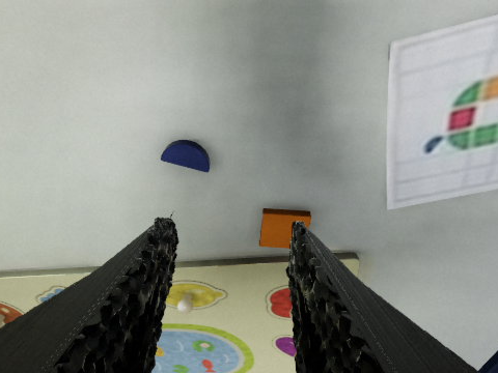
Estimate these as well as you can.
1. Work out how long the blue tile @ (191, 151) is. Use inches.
0.8 in.
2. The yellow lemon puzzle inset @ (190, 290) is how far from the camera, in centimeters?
20.1 cm.
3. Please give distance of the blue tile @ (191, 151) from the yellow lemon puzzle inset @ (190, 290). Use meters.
0.108 m.
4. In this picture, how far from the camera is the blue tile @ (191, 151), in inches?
5.4 in.
